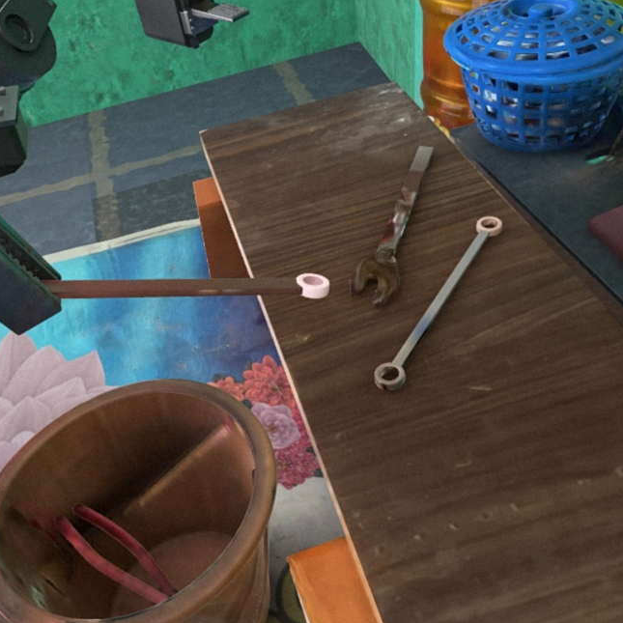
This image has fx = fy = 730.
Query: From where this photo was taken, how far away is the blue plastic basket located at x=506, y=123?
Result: 86.7 centimetres
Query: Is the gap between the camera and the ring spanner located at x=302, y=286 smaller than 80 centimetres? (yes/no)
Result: Yes
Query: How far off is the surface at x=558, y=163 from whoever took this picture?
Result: 87.1 centimetres
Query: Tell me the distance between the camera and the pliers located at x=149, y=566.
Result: 47.2 centimetres
